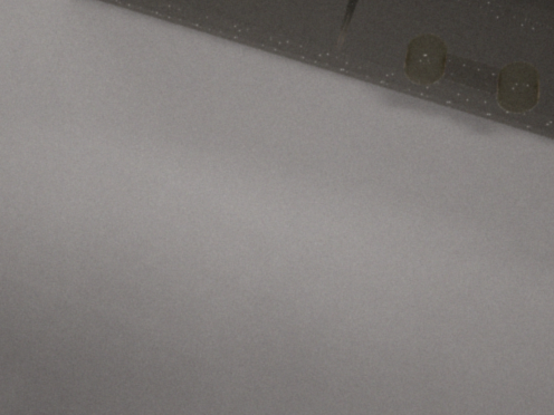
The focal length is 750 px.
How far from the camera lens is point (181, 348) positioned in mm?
163

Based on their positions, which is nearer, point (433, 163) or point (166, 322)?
point (166, 322)

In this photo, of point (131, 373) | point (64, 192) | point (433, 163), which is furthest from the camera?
point (433, 163)

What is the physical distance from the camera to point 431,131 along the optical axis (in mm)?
214

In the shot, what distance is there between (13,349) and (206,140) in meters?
0.073

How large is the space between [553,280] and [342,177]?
0.193 feet

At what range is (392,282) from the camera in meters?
0.183

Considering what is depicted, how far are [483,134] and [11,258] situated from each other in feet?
0.438

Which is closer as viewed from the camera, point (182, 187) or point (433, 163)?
point (182, 187)

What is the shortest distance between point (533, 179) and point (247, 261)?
0.287ft

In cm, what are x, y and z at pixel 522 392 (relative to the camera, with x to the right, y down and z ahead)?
(5.5, 4.2, 17.4)

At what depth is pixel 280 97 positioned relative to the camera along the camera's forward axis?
21.0 centimetres

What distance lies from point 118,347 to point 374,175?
0.270ft

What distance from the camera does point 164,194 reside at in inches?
7.25

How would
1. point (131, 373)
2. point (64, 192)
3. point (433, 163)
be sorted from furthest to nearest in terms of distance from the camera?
point (433, 163)
point (64, 192)
point (131, 373)

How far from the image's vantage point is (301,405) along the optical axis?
0.162 metres

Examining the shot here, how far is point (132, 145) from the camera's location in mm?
191

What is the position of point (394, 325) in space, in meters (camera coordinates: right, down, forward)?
(0.027, 0.027, 0.177)

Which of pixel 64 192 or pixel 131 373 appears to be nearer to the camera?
pixel 131 373

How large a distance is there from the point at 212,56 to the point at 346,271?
7.6cm

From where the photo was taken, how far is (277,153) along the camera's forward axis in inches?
7.82

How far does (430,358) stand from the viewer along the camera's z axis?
17.4 centimetres

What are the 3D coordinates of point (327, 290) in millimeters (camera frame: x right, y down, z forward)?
(12, 20, 179)
